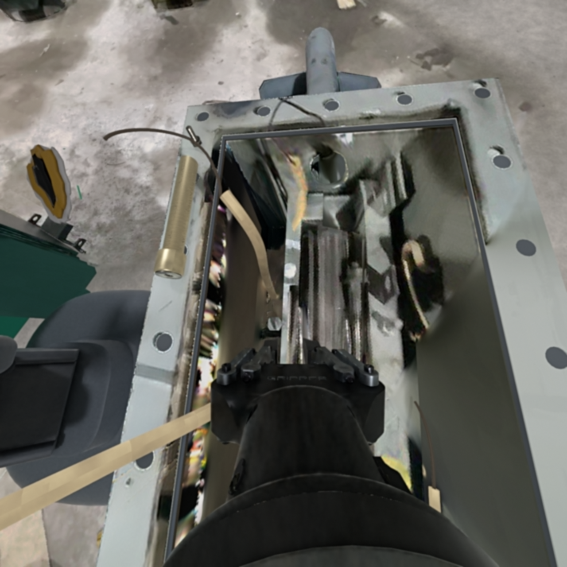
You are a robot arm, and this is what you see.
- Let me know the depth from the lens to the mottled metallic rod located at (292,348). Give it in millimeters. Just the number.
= 233
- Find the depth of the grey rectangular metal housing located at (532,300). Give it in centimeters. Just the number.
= 15.2
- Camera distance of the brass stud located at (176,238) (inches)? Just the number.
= 6.9
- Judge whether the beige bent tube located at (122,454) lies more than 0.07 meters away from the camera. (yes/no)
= yes
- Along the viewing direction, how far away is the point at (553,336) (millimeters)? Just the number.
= 145
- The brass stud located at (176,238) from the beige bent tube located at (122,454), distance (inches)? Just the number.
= 5.7
